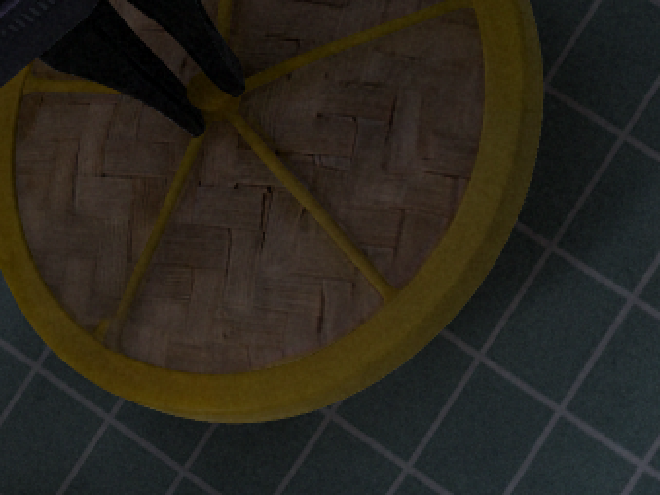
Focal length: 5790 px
Let me know the depth of the spot at pixel (217,190). Give it in feet. Answer: Around 6.8 ft
Let me know the depth of the spot at pixel (456,117). Give it in feet. Answer: Around 6.7 ft
Let me know the depth of the spot at pixel (232,406). Give it in feet. Answer: Around 6.8 ft
Let me know the depth of the spot at pixel (129,47). Give it in feet. Answer: Around 6.7 ft
